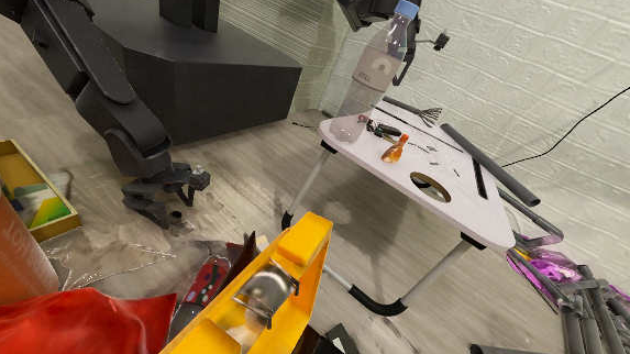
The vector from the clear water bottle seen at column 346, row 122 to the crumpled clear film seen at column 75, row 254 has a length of 19.1 inches.
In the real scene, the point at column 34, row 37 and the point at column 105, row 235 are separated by 12.0 inches, point to point.
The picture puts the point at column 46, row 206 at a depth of 13.5 inches.
